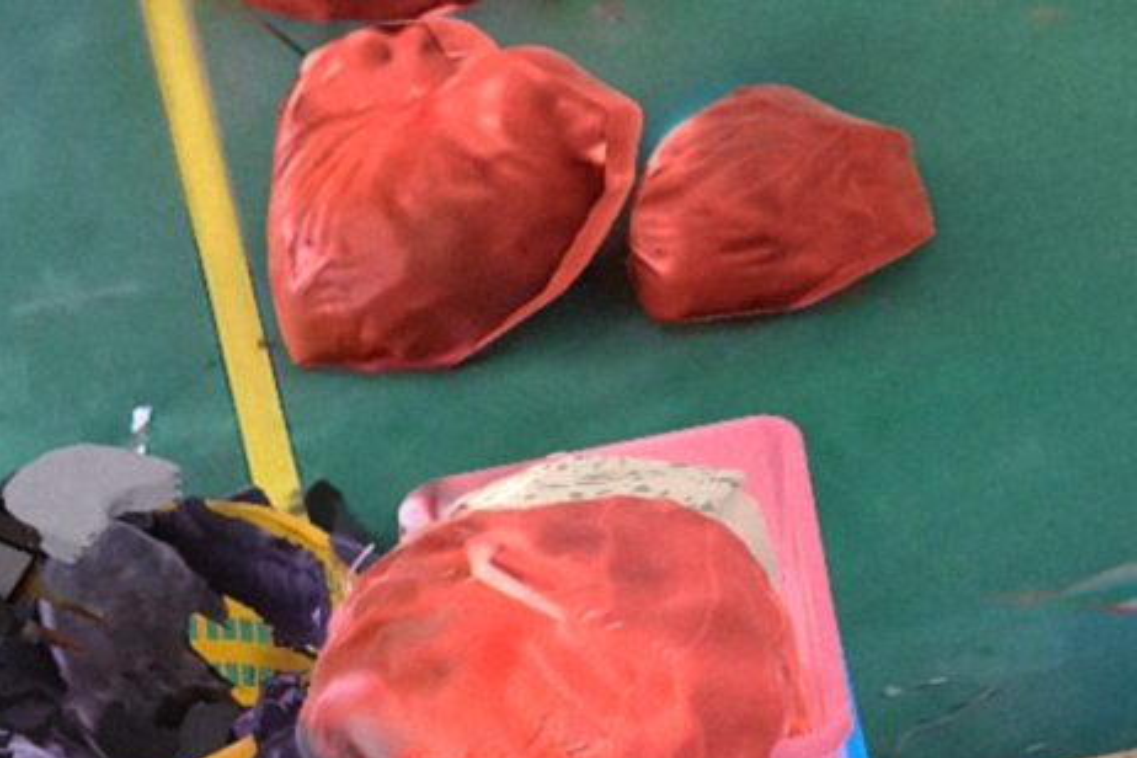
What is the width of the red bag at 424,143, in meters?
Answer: Roughly 0.40 metres
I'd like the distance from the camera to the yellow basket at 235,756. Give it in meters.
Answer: Roughly 4.94 metres
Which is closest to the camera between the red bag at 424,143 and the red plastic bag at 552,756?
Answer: The red plastic bag
